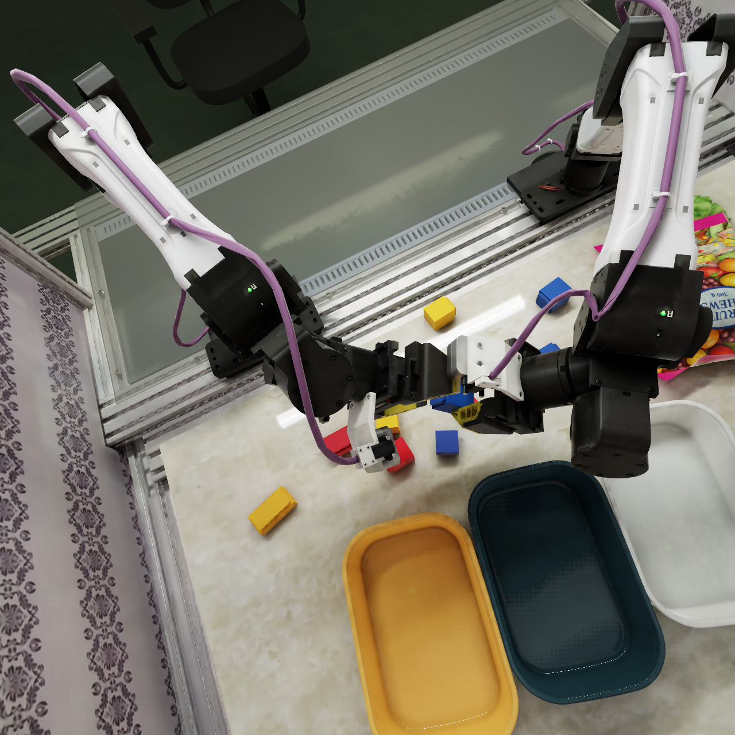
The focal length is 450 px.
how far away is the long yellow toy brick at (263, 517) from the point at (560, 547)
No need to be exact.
Roughly 16 inches in a straight line.
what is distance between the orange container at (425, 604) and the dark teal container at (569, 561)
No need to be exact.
It's about 8 inches.
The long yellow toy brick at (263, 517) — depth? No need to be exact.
It's about 25 inches away.
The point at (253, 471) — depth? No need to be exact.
Maybe 27 inches.
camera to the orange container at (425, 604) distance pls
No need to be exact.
Estimated at 23 inches.
